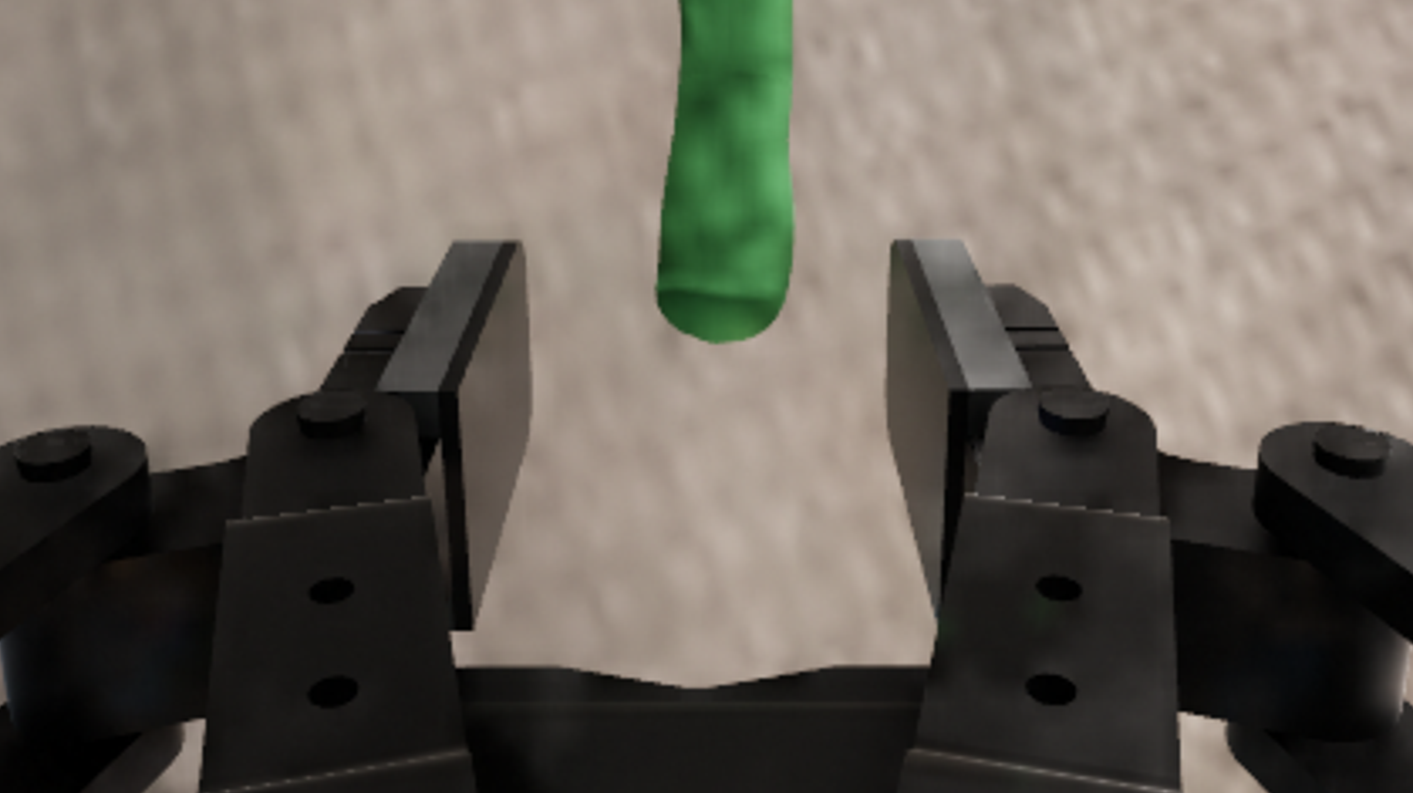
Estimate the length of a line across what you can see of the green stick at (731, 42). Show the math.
Real size: about 1.2 cm
Edge pixels: (681, 42), (792, 42)
Apparent size = 792 - 681 = 111 px
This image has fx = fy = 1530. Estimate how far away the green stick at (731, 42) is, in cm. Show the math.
Depth = focal length * real size / apparent size = 1530 * 1.2 / 111 = 16.5 cm
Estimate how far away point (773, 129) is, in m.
0.157
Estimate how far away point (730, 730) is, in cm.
8.2
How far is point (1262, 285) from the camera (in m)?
0.219
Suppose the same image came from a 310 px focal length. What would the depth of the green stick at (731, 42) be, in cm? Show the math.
Depth = focal length * real size / apparent size = 310 * 1.2 / 111 = 3.4 cm
